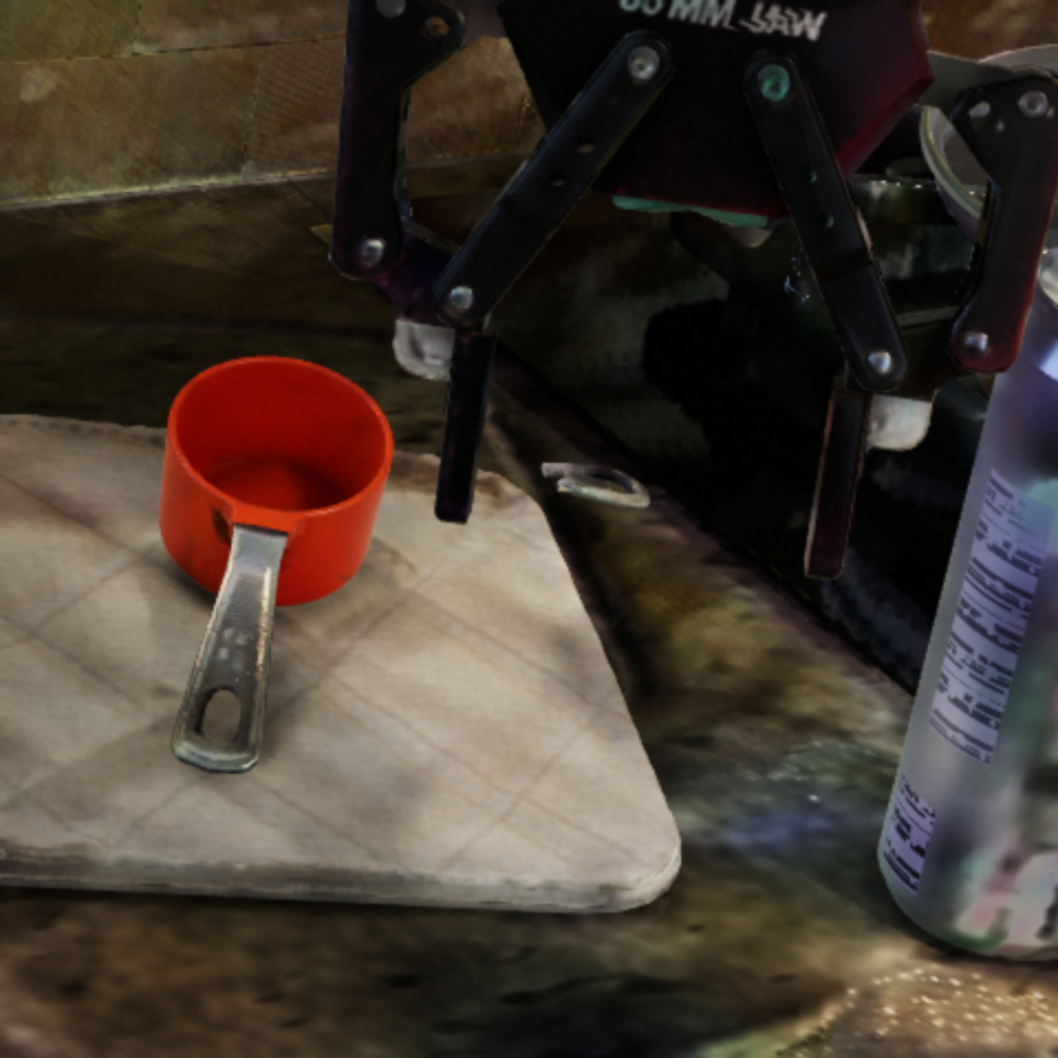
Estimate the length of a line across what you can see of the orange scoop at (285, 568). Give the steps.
Actual size ≈ 4.3 cm
Opposite edges: (169, 557), (352, 575)
Apparent size = √((352 − 169)² + (575 − 557)²) = 184 px
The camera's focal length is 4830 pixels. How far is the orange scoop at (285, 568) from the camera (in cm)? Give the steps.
Depth = focal length × actual size / apparent size = 4830 × 4.3 / 184 = 112.9 cm
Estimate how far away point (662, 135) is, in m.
0.93
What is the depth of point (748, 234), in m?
1.32
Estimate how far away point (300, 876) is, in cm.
103.6
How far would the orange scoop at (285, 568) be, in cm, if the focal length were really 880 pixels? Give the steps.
Depth = focal length × actual size / apparent size = 880 × 4.3 / 184 = 20.6 cm
